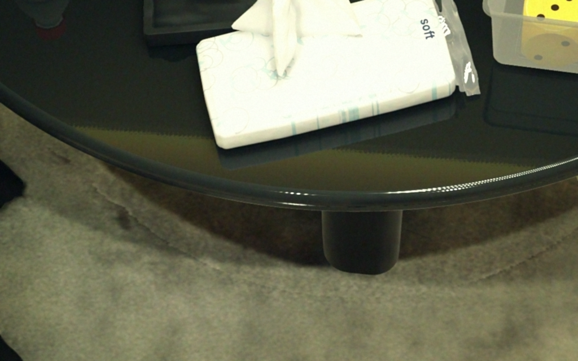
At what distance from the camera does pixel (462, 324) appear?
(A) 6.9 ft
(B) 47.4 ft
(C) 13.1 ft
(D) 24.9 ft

(A) 6.9 ft

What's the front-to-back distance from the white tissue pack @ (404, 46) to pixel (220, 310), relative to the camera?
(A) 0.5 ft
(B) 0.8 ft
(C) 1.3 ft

(C) 1.3 ft

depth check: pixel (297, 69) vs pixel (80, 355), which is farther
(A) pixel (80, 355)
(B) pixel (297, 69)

(A) pixel (80, 355)

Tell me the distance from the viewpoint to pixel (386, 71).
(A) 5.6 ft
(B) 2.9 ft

(A) 5.6 ft

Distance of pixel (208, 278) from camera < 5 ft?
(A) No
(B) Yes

(A) No

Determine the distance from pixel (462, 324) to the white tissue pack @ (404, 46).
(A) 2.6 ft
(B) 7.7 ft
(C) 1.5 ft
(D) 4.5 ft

(C) 1.5 ft

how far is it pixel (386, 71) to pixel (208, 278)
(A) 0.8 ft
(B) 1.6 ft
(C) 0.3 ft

(B) 1.6 ft

